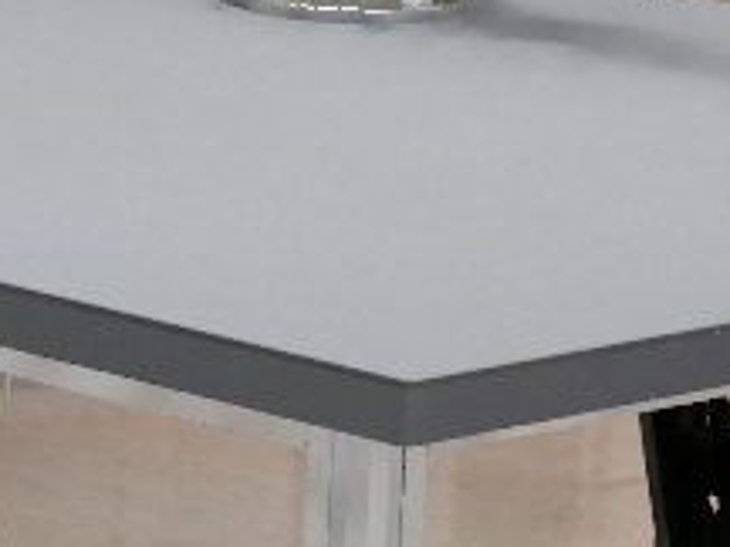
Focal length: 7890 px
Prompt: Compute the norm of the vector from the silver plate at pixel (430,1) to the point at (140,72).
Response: 0.9 feet.

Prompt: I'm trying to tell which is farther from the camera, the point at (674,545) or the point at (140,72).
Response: The point at (674,545).

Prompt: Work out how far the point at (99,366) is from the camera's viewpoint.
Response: 11.7 feet.

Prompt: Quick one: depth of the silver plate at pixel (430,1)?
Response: 14.2 feet.

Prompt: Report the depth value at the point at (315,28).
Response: 14.1 feet.

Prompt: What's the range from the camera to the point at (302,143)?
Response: 13.0 feet.

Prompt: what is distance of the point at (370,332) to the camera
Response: 11.6 feet.

